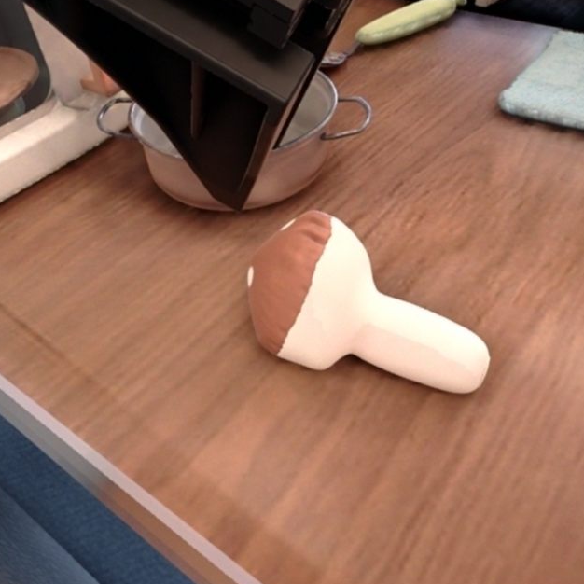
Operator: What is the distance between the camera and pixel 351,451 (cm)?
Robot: Approx. 16.6 cm
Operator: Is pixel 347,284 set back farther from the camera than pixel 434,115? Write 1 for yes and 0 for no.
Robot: 0
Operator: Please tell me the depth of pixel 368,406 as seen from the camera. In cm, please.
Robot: Approx. 17.7 cm
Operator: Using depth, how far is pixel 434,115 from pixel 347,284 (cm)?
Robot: Approx. 17.7 cm
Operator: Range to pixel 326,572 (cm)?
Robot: Approx. 14.3 cm
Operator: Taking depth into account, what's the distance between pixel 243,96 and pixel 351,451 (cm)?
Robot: Approx. 11.0 cm
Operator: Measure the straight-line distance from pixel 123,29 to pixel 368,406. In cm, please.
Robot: Approx. 13.4 cm
